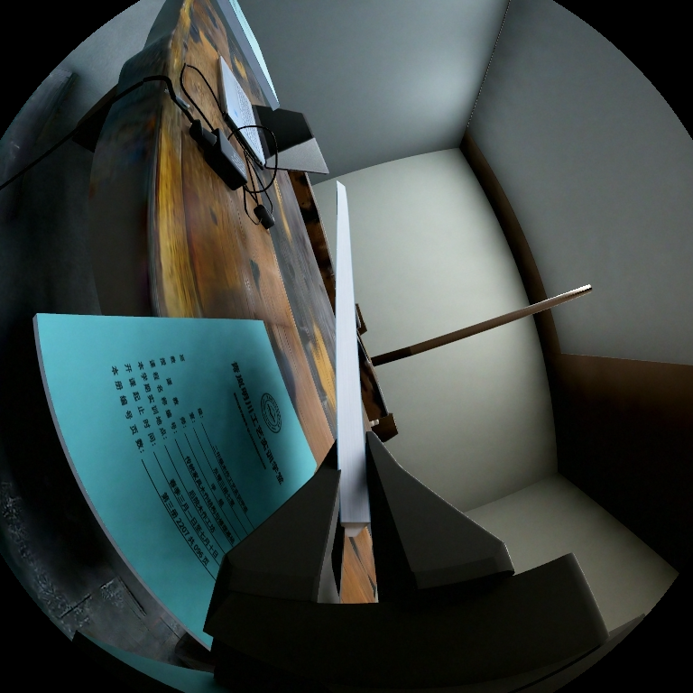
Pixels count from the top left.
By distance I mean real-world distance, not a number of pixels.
The distance from point [179, 194] to point [146, 198] is 5.6 cm.
Given the charger cord @ [263, 214] and the black laptop charger brick @ [232, 164], the farther one from the lens is the charger cord.
Measured point to point, point [189, 278] and the charger cord @ [263, 214] are 33.1 cm apart.
Taking depth into account, point [243, 428] and the black laptop charger brick @ [232, 164] are 34.6 cm apart.
In camera coordinates, point [146, 198] has a depth of 16.0 cm.
